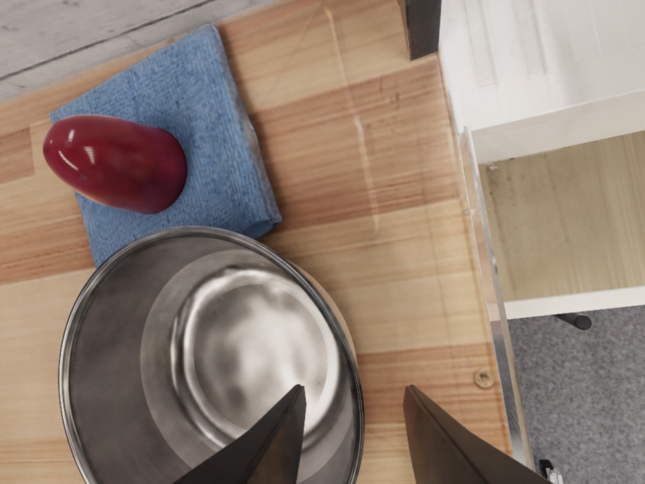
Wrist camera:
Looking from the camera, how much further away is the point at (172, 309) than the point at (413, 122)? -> 1.0 in.
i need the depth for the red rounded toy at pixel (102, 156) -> 5.1 in.
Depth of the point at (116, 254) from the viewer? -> 4.9 in.
